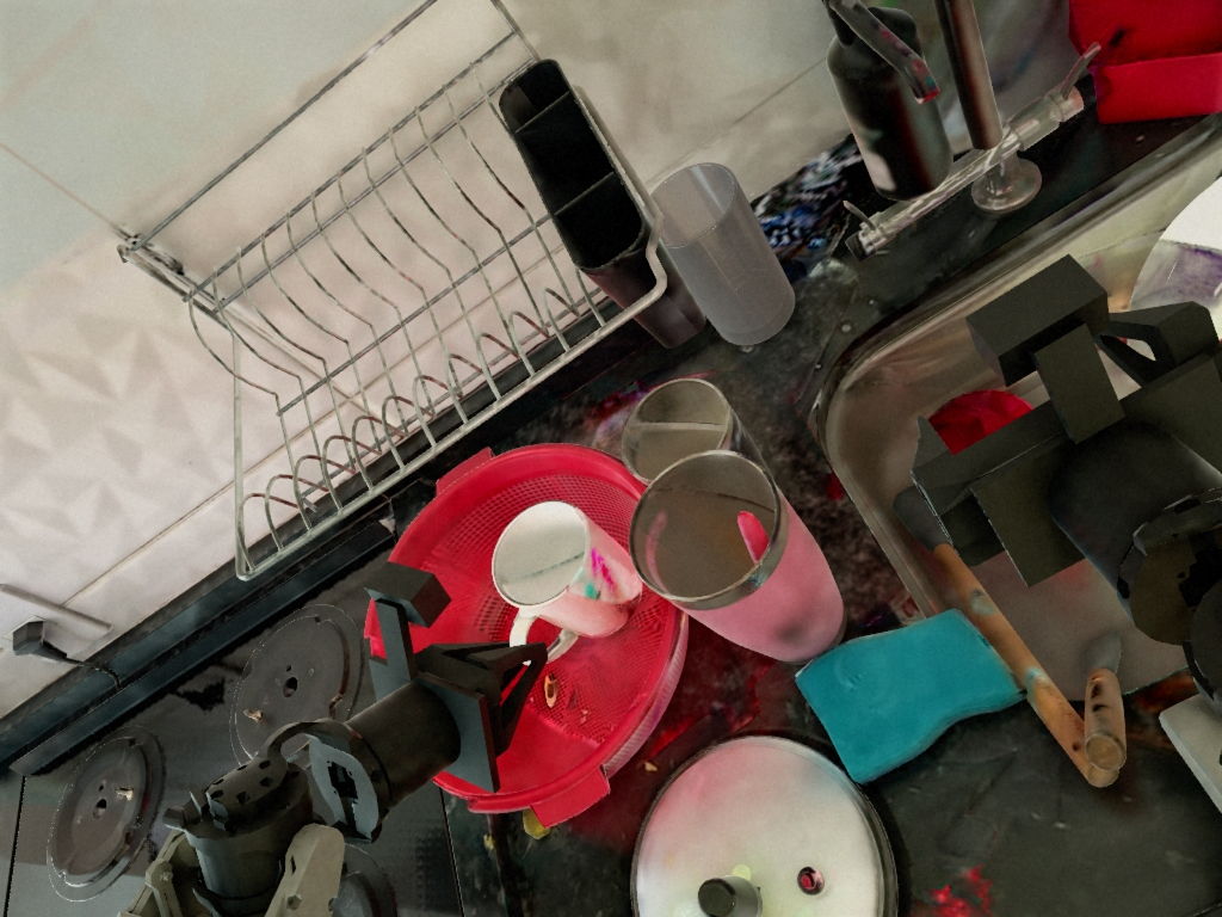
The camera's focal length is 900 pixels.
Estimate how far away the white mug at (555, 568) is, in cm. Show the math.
Real size ≈ 10.5 cm
Edge pixels: (527, 508), (587, 637)
Size in the image = sqrt((587 - 527)^2 + (637 - 508)^2) = 142 px
Distance = focal length * real size / size in the image = 900 * 10.5 / 142 = 66.5 cm
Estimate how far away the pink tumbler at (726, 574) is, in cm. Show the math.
Real size ≈ 8.6 cm
Edge pixels: (679, 608), (801, 521)
Size in the image = sqrt((801 - 679)^2 + (608 - 521)^2) = 150 px
Distance = focal length * real size / size in the image = 900 * 8.6 / 150 = 51.6 cm
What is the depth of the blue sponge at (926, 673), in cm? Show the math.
Real size ≈ 11.0 cm
Edge pixels: (825, 728), (986, 641)
Size in the image = sqrt((986 - 825)^2 + (728 - 641)^2) = 183 px
Distance = focal length * real size / size in the image = 900 * 11.0 / 183 = 54.1 cm
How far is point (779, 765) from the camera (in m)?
0.566
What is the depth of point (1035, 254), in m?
0.690
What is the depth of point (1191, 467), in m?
0.333
